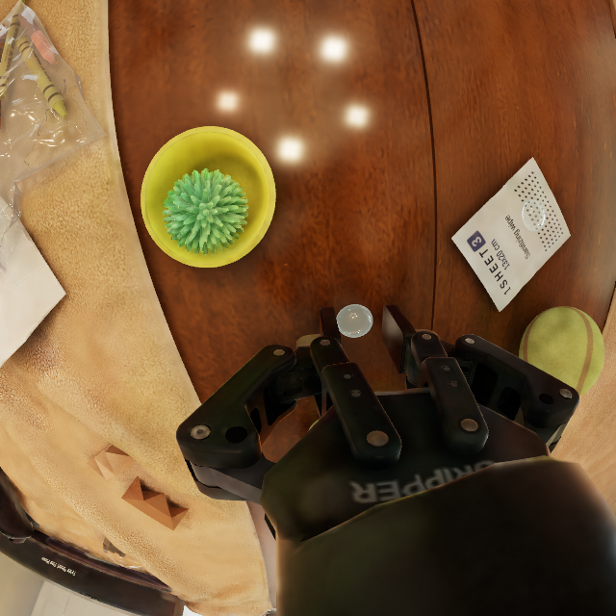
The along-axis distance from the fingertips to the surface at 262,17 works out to 0.9 cm.
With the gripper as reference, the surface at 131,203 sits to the left.
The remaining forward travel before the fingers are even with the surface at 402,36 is 1.0 cm.
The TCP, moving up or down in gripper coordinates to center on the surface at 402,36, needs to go 16.1 cm up.
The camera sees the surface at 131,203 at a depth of 14.8 cm.
